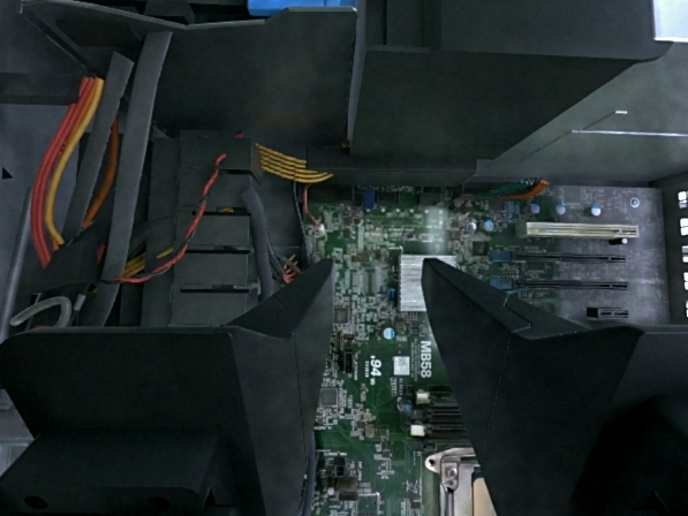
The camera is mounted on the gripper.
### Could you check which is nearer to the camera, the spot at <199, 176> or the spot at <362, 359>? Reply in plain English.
From the camera's viewpoint, the closer of the spot at <199, 176> and the spot at <362, 359> is the spot at <199, 176>.

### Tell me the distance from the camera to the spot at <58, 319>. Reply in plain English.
In camera coordinates, the spot at <58, 319> has a depth of 144 mm.

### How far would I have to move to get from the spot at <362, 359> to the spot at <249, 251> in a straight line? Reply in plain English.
distance from the spot at <362, 359> to the spot at <249, 251> is roughly 124 mm

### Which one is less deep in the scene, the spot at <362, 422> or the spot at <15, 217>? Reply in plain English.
Of the spot at <362, 422> and the spot at <15, 217>, the shallower in depth is the spot at <15, 217>.

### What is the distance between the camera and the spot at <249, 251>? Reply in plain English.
Seen from the camera, the spot at <249, 251> lies at a depth of 171 mm.

